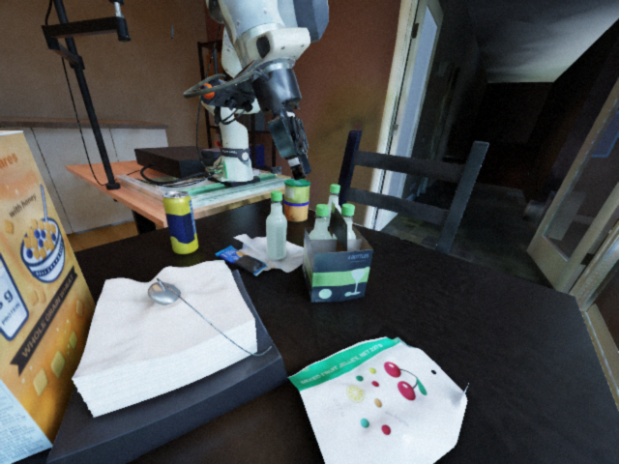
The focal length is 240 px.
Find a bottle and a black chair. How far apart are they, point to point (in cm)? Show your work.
Bottle: at (275, 243), depth ≈ 55.6 cm
Black chair: at (380, 159), depth ≈ 78.7 cm
Difference in the image plane ≈ 41.2 cm
Depth difference = 78.7 − 55.6 = 23.1 cm
Straight-line distance = √(difference in the image plane² + depth difference²) = √(41.2² + 23.1²) = 47.2 cm
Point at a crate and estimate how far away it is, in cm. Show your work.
Position in the image: (325, 276)
Opposite edges: (334, 301), (340, 213)
Span in the image = √((340 − 334)² + (301 − 213)²) = 88 px
Physical span ≈ 17.0 cm
Depth = focal length × physical span / span in the image = 240 × 17.0 / 88 = 46.4 cm
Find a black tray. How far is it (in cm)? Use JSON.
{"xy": [107, 436], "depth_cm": 22.2}
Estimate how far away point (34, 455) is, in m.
0.236
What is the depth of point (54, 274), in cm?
28.8
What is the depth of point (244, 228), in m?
0.737
